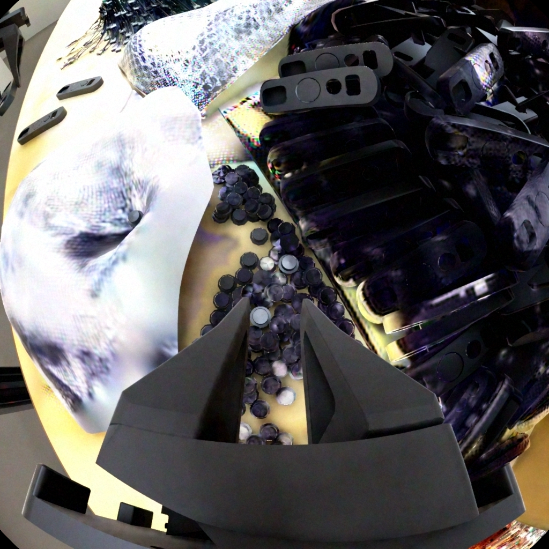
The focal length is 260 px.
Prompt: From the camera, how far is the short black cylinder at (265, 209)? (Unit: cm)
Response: 17.0 cm

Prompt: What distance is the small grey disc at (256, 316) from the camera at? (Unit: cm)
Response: 15.3 cm

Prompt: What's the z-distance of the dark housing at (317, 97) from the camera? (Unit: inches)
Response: 5.7 in

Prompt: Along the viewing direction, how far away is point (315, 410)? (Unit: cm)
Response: 8.8 cm

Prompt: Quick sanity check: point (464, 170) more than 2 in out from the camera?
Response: yes

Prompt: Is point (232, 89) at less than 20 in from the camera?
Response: yes

